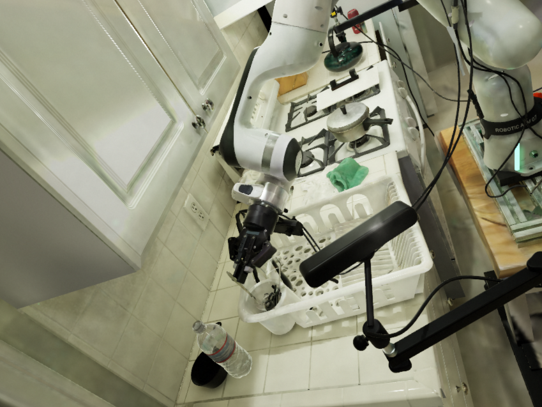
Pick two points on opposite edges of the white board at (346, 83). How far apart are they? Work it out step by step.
Real size ≈ 29.5 cm
Edges: (316, 98), (377, 70)
Apparent size = √((377 - 316)² + (98 - 70)²) = 67 px
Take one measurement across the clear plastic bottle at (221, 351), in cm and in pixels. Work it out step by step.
Real size ≈ 6.1 cm
Edges: (214, 360), (234, 339)
Apparent size = √((234 - 214)² + (360 - 339)²) = 29 px
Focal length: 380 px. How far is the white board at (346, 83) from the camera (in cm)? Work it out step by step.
Depth = focal length × real size / apparent size = 380 × 29.5 / 67 = 167.3 cm
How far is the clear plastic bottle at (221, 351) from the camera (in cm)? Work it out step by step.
Depth = focal length × real size / apparent size = 380 × 6.1 / 29 = 79.9 cm
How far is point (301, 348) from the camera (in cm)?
87.5
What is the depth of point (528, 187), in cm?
90.2
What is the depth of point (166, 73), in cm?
75.5
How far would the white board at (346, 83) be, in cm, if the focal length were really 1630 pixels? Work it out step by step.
Depth = focal length × real size / apparent size = 1630 × 29.5 / 67 = 717.7 cm
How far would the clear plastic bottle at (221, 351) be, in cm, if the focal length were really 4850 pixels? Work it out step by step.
Depth = focal length × real size / apparent size = 4850 × 6.1 / 29 = 1020.2 cm
